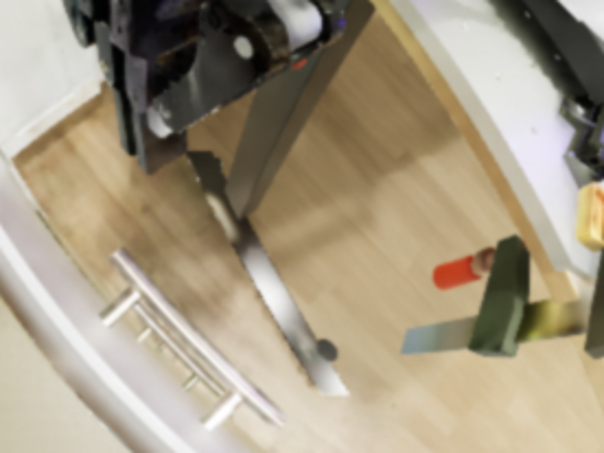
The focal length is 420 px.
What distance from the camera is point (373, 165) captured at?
1.22m

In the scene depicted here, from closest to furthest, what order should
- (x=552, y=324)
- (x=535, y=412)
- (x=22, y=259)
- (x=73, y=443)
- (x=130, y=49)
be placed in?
1. (x=73, y=443)
2. (x=130, y=49)
3. (x=22, y=259)
4. (x=552, y=324)
5. (x=535, y=412)

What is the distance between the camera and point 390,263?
1151mm

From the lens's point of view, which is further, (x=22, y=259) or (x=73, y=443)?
(x=22, y=259)

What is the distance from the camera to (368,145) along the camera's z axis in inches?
48.77

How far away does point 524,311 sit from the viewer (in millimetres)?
248

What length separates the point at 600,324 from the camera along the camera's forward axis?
179 millimetres

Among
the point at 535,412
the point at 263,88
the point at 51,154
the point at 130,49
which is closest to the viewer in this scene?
the point at 130,49

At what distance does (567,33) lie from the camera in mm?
211

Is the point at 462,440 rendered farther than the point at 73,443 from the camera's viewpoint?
Yes

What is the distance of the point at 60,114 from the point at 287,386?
33.41 inches

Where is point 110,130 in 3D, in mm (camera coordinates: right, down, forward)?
(-512, -252, 1028)

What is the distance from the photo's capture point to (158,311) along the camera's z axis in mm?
208

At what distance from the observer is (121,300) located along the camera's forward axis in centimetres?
20.6

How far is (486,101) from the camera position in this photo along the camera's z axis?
0.21 meters

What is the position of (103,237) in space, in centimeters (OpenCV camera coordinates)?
(-48.3, 2.7, 95.5)

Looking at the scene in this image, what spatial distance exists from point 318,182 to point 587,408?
129.2cm

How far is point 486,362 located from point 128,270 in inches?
47.63

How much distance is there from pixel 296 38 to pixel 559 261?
0.659 feet

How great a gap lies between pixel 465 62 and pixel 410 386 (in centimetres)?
101.9

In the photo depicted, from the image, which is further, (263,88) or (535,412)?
(535,412)

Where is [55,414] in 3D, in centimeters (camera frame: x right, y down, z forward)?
(-6.1, 4.6, 8.5)

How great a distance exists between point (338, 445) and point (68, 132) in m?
1.07
